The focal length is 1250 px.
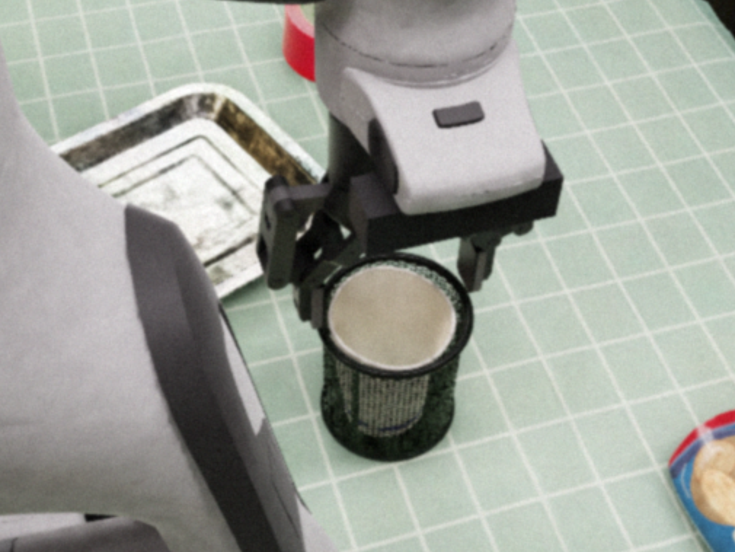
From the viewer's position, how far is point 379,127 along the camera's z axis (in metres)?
0.52

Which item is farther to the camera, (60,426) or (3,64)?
(60,426)

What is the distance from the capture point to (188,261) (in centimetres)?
30.4

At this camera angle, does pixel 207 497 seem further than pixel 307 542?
No

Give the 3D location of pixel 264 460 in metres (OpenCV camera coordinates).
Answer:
(-0.028, 0.050, 0.337)

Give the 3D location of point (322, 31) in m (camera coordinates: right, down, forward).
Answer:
(-0.019, -0.105, 0.535)

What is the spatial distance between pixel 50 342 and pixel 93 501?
5.4cm

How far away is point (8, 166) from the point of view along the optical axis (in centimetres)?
24.0

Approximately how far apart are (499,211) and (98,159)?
0.45 meters

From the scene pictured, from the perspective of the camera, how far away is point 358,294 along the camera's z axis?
2.447ft

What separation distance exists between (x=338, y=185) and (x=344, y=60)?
90mm

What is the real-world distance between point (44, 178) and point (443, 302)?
0.48 meters

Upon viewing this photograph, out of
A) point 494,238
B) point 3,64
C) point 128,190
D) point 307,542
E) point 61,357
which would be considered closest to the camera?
point 3,64

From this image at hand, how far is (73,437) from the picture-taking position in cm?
27.3

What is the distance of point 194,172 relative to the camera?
2.987 feet

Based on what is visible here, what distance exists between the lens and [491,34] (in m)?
0.52

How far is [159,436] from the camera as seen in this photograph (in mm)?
290
